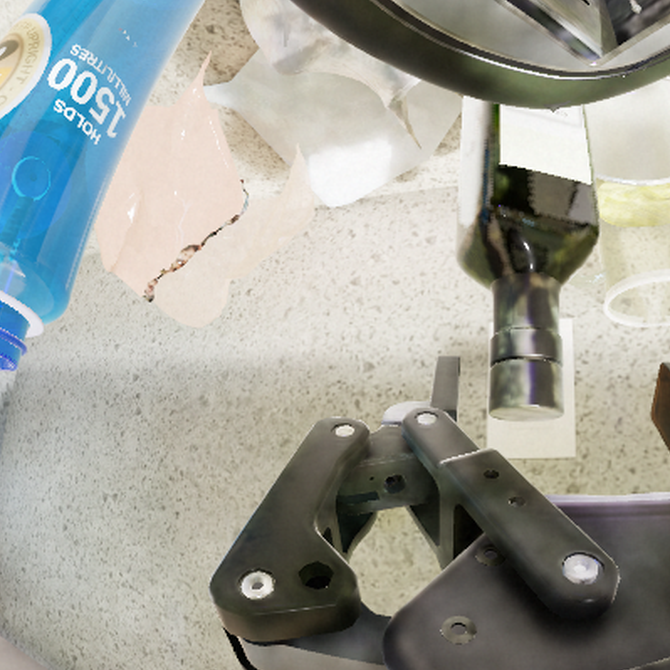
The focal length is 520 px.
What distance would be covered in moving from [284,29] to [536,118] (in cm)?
16.9

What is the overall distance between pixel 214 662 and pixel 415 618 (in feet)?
1.550

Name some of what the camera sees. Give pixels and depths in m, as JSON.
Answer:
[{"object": "pink plastic packaging", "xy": [153, 198], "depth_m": 0.407}, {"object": "olive oil bottle", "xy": [502, 244], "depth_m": 0.194}, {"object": "blue water bottle", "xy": [44, 89], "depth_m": 0.181}]

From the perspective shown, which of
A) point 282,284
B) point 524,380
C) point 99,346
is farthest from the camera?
point 99,346

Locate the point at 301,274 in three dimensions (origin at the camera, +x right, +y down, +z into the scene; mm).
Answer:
(-35, -61, 532)

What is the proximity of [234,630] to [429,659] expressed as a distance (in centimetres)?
3.1

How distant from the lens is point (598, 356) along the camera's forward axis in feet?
1.213

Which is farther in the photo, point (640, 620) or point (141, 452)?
point (141, 452)

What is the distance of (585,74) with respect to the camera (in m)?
0.130

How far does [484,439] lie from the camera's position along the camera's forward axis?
391 mm

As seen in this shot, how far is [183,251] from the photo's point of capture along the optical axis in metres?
0.406

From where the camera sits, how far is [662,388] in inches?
5.42

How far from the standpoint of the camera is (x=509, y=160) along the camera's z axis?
0.196 metres

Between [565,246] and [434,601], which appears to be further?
[565,246]

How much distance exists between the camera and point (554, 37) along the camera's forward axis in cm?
11.7

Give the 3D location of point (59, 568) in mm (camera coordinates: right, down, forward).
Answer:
(-370, 287, 567)

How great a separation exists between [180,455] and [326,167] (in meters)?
0.325

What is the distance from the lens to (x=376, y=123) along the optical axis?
41.6 cm
